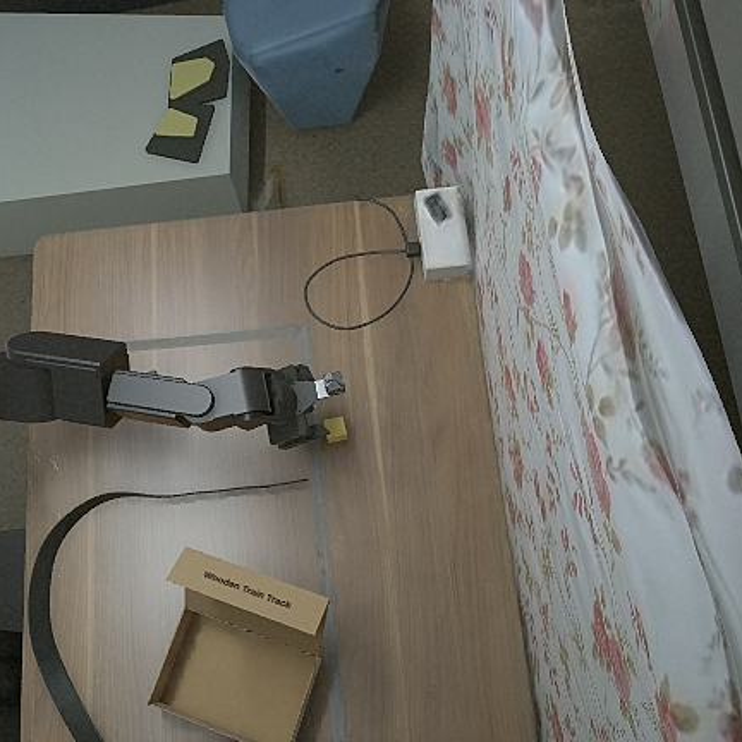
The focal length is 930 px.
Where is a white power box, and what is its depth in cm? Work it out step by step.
Pixel: (445, 260)
Edge pixels: (437, 189), (449, 277)
Span in pixels = √((449 − 437)² + (277 − 189)²) = 89 px
Actual span ≈ 14.5 cm
Depth = focal length × actual span / span in pixels = 930 × 14.5 / 89 = 151.5 cm
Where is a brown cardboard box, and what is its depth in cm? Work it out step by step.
Pixel: (237, 691)
Edge pixels: (175, 631), (315, 678)
Span in pixels = √((315 − 175)² + (678 − 631)²) = 148 px
Actual span ≈ 21.1 cm
Depth = focal length × actual span / span in pixels = 930 × 21.1 / 148 = 132.6 cm
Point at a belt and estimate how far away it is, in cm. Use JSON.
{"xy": [59, 691], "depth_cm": 135.4}
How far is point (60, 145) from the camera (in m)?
2.334
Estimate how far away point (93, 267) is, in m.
1.572
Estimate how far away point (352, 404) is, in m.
1.436
